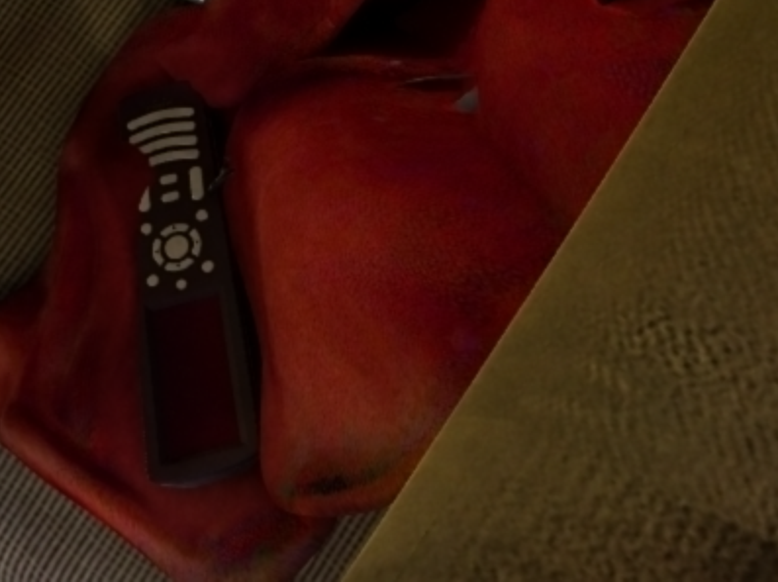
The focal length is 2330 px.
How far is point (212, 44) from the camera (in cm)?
130.6
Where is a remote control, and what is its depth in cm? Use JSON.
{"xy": [194, 402], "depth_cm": 120.8}
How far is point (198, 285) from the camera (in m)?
1.24
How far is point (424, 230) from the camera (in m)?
1.12
